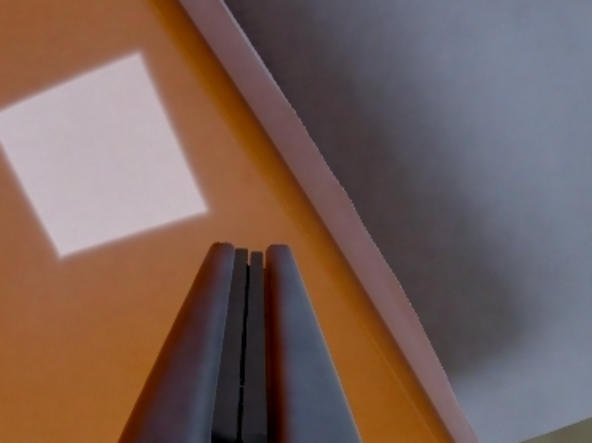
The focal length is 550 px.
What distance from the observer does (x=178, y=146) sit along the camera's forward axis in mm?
124

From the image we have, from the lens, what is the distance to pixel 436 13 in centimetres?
26.5

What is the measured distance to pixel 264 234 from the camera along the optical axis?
13.4 cm

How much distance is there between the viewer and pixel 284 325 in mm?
58

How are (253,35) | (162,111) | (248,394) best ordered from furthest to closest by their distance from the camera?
(253,35)
(162,111)
(248,394)

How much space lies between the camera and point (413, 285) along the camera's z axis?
1.082 ft

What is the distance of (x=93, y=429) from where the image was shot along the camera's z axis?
16.2 centimetres

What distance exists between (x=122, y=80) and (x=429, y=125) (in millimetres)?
206

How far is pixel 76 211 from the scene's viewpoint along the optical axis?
0.426 feet

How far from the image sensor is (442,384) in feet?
0.614

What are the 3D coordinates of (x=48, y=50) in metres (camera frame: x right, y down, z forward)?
(-0.056, -0.040, 0.113)

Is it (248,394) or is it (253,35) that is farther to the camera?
(253,35)

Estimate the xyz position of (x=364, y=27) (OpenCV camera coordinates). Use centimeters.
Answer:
(3.5, -9.8, 26.7)

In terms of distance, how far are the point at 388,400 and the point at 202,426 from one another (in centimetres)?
13.0

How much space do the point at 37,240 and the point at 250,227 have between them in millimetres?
56

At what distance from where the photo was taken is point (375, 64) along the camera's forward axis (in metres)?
0.275

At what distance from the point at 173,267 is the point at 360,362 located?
0.059 metres

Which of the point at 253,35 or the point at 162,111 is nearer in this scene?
the point at 162,111

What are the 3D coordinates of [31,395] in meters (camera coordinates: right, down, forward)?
(-0.084, 0.056, 0.156)

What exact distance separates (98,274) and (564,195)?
27.8 centimetres

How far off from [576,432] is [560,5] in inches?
26.65

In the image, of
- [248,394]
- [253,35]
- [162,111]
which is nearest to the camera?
[248,394]
